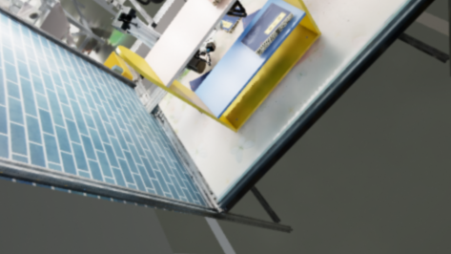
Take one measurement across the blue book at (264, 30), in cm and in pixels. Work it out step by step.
Real span ≈ 18.7 cm
Edge pixels: (250, 49), (283, 8)
Span in the image = sqrt((283 - 250)^2 + (49 - 8)^2) = 53 px
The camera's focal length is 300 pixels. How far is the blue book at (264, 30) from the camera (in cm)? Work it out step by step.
Distance from the camera = focal length * real span / span in the image = 300 * 18.7 / 53 = 105.8 cm
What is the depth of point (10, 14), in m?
1.30
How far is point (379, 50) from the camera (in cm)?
110.8
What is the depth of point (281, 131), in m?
1.15
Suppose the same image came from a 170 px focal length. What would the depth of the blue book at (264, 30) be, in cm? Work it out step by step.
Distance from the camera = focal length * real span / span in the image = 170 * 18.7 / 53 = 60.0 cm
